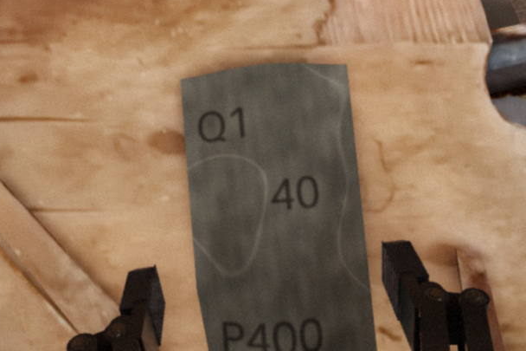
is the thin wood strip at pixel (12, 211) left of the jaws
Yes
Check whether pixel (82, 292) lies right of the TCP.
No
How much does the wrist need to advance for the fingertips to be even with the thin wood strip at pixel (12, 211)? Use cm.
3.9 centimeters
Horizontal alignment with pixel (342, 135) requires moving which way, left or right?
Right
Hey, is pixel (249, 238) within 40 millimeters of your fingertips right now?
Yes
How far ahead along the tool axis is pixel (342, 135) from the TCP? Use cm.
4.7 centimeters
